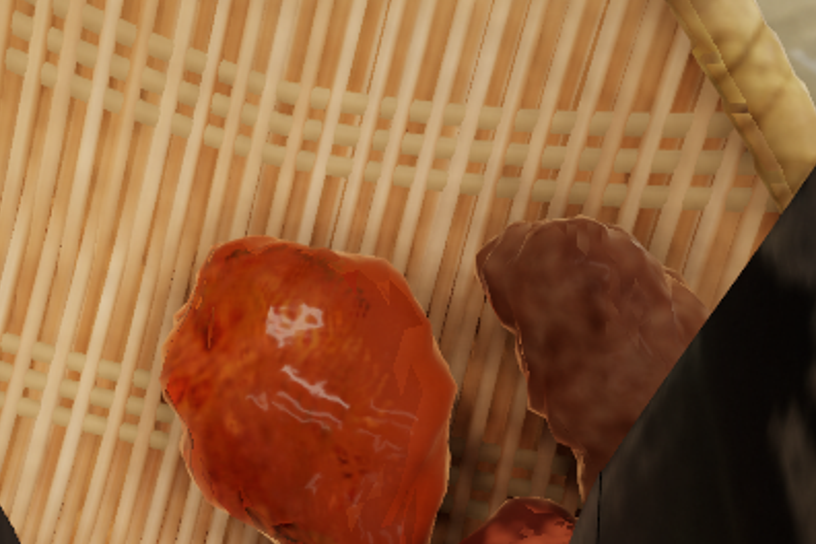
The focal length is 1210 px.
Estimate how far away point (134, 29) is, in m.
0.144
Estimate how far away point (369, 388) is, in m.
0.127
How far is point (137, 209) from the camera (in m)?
0.150
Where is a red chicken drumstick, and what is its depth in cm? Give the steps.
Pixel: (353, 477)
Edge pixels: (169, 405), (448, 432)
Apparent size = √((448 − 169)² + (432 − 405)²) = 280 px
Actual size ≈ 3.1 cm
Distance = focal length × actual size / apparent size = 1210 × 3.1 / 280 = 13.4 cm
